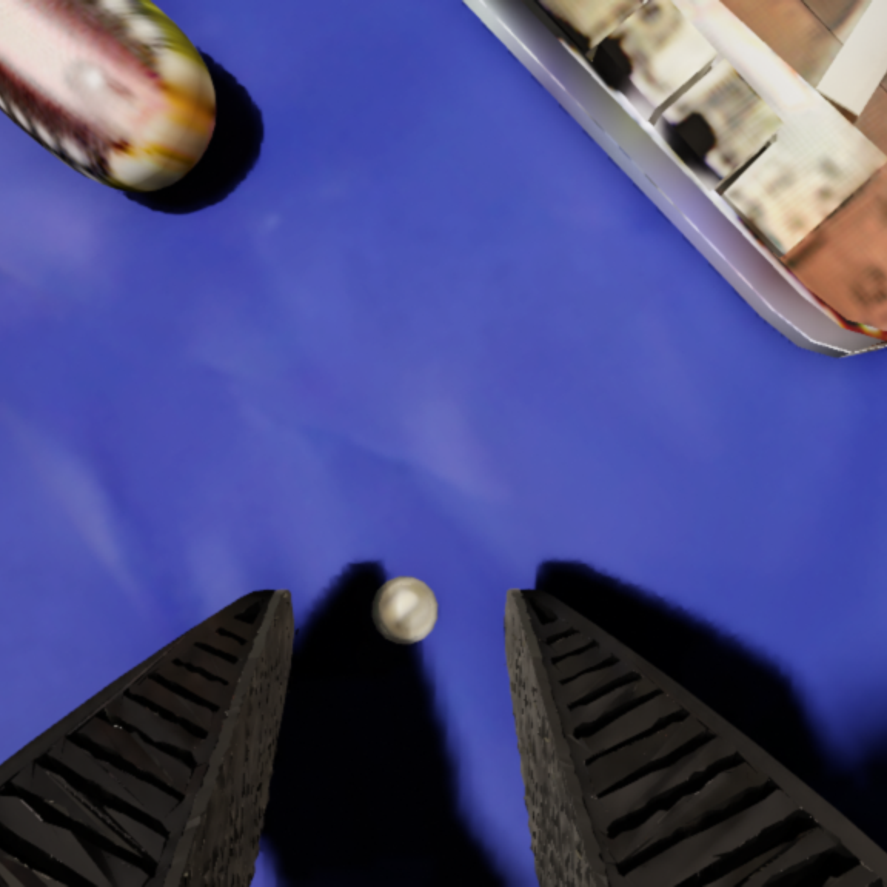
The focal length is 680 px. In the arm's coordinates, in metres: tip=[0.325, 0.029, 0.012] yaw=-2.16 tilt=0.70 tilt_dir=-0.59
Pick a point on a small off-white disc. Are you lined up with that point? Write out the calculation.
Small off-white disc: at (391, 602)
Going straight down, the gripper lands at: (402, 583)
Error right in the picture ≈ -0.002 m
Error up in the picture ≈ -0.004 m
Picture right, in the arm's axes = (cos(yaw), sin(yaw)) = (cos(-2.16), sin(-2.16)) = (-0.556, -0.831)
Picture up, in the arm's axes = (-sin(yaw), cos(yaw)) = (0.831, -0.556)
Move = error right × picture right + error up × picture up = -0.002 × (-0.556, -0.831) + (-0.004) × (0.831, -0.556) = (-0.002, 0.004) m
Goal = tip + move = (0.325, 0.029) + (-0.002, 0.004) = (0.323, 0.033) m
Distance to move = √((-0.002)² + 0.004²) = 0.004 m
Lined up (within 0.02 m)? 0.004 < 0.02, so yes
